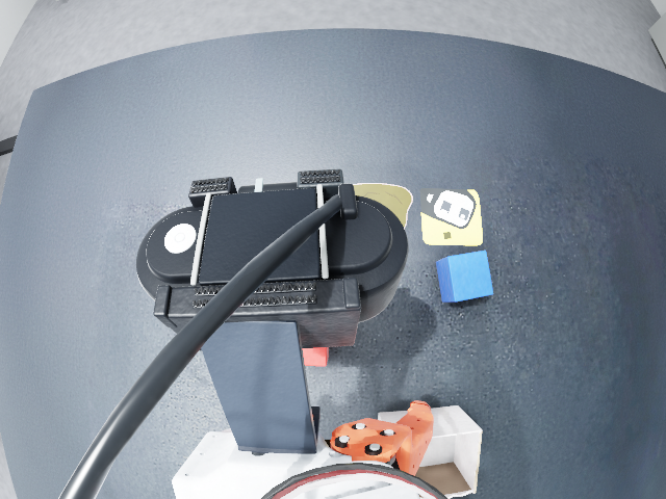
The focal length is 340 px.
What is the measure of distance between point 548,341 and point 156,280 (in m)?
0.270

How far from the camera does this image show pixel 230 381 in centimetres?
7.2

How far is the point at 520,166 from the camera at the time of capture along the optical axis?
0.248m

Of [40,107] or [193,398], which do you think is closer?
[193,398]

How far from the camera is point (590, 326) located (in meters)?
0.225

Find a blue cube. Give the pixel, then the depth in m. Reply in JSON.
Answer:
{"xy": [468, 285], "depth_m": 0.206}

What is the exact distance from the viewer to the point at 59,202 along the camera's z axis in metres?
0.256

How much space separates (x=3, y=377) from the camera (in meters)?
0.229

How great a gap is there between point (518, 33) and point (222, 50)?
144.0cm

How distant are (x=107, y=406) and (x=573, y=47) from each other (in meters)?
1.911

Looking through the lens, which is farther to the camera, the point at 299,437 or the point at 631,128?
the point at 631,128

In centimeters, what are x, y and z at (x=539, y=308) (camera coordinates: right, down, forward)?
(16.2, 4.6, 22.9)

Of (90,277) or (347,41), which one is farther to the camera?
(347,41)

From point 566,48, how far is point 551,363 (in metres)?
1.606

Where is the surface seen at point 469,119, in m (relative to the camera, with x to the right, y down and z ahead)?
(0.115, -0.110, 0.255)

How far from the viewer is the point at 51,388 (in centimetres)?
22.8

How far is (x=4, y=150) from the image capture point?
1.073m

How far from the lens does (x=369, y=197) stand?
0.246 m
